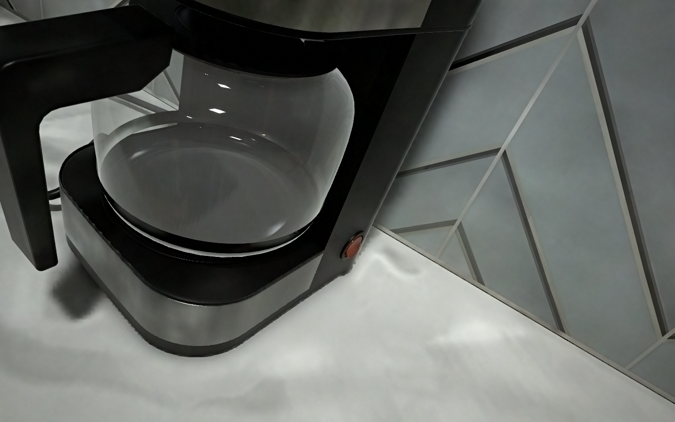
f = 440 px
Query: how far is it the point at 623,202 to the point at 357,102
(A) 171 millimeters
(B) 92 millimeters
Result: (A) 171 millimeters
Query: From this vantage point, how far off is the point at 26,236?
(A) 72 millimeters
(B) 48 millimeters
(C) 165 millimeters
(D) 109 millimeters
Result: (C) 165 millimeters
Query: distance from the point at 26,236 to the point at 653,385?
(A) 382 millimeters
(B) 1464 millimeters
(C) 748 millimeters
Result: (A) 382 millimeters
Query: depth from camera for the point at 314,219
(A) 742 millimeters
(B) 234 millimeters
(C) 1320 millimeters
(D) 417 millimeters
Result: (B) 234 millimeters
Query: What's the as-the-crow-flies distance from the point at 280,298 to the point at 12,208?
(A) 129 millimeters
(B) 264 millimeters
Result: (A) 129 millimeters
Query: How far does the camera sit from the point at 623,202?
(A) 264 millimeters
(B) 530 millimeters
Result: (A) 264 millimeters
Query: What's the range from the camera to the point at 12,208?
(A) 303 millimeters
(B) 162 millimeters
Result: (B) 162 millimeters
Query: depth from camera for the point at 653,385
(A) 457 millimeters
(B) 306 millimeters
(C) 204 millimeters
Result: (B) 306 millimeters
